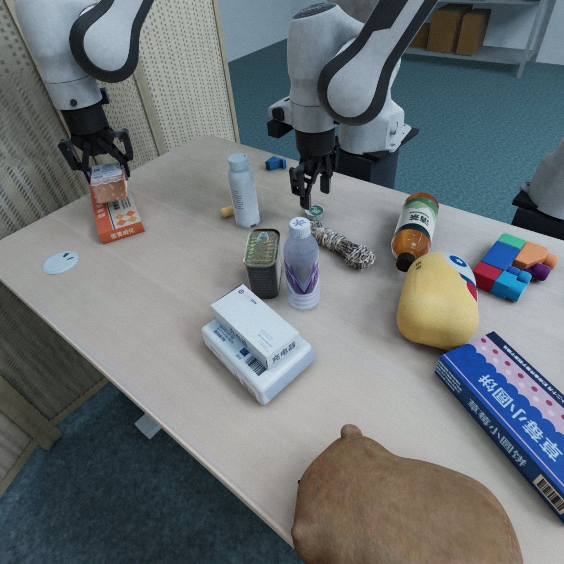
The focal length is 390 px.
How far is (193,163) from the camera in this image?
3.549ft

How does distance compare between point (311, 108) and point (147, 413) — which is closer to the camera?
point (147, 413)

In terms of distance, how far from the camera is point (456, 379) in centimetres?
51.7

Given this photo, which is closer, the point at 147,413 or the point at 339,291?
the point at 147,413

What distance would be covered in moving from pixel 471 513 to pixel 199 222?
72.3 cm

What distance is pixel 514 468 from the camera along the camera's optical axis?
46.3cm

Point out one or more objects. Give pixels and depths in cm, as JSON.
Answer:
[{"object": "yellow plush toy", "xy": [437, 285], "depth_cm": 55.6}, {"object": "colourful toy building blocks", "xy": [507, 269], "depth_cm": 65.8}, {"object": "brown snack pack", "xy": [112, 181], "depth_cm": 82.0}, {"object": "amber tea bottle", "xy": [410, 226], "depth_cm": 69.9}, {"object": "white tissue pack", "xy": [230, 357], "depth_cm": 55.5}, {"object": "small white box", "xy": [245, 311], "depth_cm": 57.0}]

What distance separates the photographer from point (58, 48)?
65.7 cm

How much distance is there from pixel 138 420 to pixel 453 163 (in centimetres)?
223.3

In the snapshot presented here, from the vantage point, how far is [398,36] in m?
0.486

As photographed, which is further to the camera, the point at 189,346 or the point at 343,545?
the point at 189,346

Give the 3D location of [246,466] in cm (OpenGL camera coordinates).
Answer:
(-4.5, -23.0, -48.9)

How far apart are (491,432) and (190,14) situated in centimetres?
164.5

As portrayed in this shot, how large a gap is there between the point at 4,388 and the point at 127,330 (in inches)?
27.83

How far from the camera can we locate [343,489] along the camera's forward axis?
37.8cm

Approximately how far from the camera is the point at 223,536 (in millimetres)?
1080

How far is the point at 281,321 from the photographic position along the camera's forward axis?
1.809ft

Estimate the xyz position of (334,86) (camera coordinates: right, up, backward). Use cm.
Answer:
(7.1, 26.8, -53.6)
